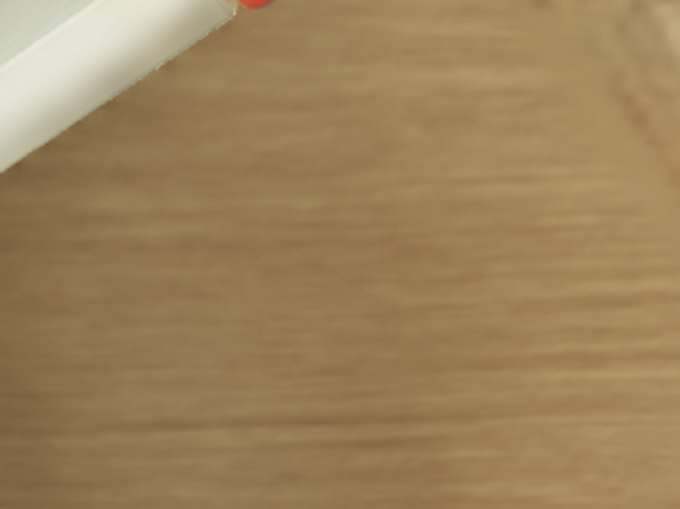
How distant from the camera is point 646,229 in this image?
21.0 cm

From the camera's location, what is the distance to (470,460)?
234 millimetres

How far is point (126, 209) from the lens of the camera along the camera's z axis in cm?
21.4

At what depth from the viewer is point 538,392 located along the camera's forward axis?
22.6 centimetres

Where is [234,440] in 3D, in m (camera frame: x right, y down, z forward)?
(-0.016, 0.029, 0.234)

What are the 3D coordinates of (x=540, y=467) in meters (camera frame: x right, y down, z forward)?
(0.032, 0.034, 0.234)

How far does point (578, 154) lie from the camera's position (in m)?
0.205

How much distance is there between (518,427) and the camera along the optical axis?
0.754 feet

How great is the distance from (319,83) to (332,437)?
0.060 m

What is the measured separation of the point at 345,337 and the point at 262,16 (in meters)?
0.051

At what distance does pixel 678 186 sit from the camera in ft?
0.678

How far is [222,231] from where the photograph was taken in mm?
215

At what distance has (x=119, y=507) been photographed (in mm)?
242

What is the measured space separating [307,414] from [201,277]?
0.029m

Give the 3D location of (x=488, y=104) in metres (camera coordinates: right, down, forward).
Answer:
(0.020, -0.020, 0.202)
